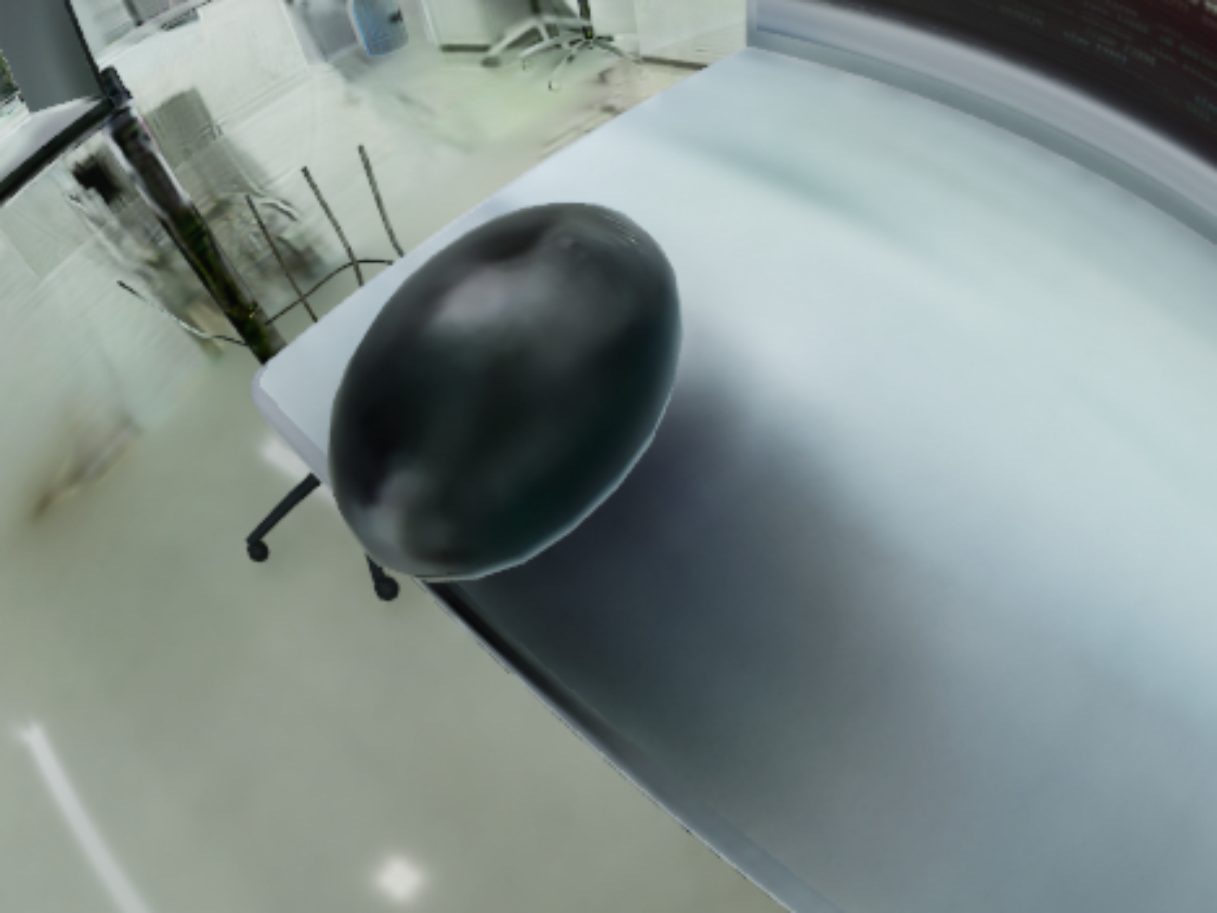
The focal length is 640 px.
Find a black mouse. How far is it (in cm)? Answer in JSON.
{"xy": [586, 365], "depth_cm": 9.0}
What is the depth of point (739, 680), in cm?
8.6
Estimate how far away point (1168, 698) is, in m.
0.063
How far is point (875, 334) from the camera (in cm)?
11.6
